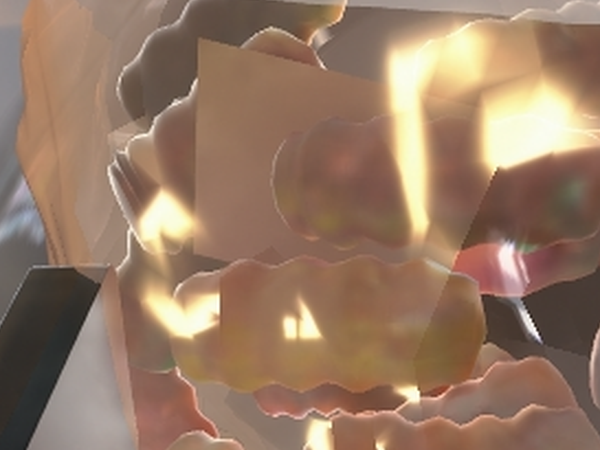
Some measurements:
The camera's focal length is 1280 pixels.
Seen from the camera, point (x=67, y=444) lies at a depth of 10 cm.
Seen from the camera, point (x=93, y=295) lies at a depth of 11 cm.
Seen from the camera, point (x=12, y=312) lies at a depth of 11 cm.
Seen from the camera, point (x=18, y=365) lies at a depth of 10 cm.
